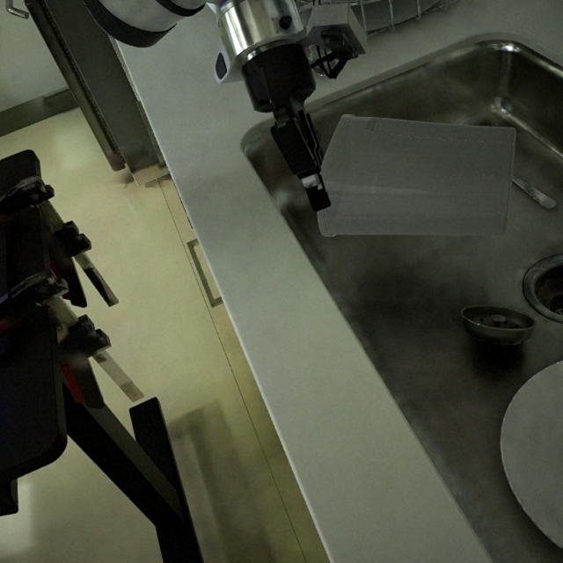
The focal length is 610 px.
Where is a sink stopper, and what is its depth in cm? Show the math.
Location: (483, 333)
Opposite edges: (463, 328), (533, 328)
Apparent span = 533 − 463 = 70 px
True span ≈ 7.1 cm
Distance from the camera = focal length × true span / apparent span = 610 × 7.1 / 70 = 61.9 cm
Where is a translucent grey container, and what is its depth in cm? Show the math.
Location: (461, 169)
Opposite edges: (319, 173), (510, 189)
Apparent span = √((510 − 319)² + (189 − 173)²) = 192 px
True span ≈ 20.1 cm
Distance from the camera = focal length × true span / apparent span = 610 × 20.1 / 192 = 63.9 cm
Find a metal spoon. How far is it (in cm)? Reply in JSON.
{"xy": [532, 190], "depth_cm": 82.7}
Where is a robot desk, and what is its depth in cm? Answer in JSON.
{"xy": [34, 417], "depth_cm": 60.1}
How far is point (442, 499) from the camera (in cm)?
44.0
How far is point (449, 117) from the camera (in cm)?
94.4
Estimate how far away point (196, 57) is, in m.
1.042
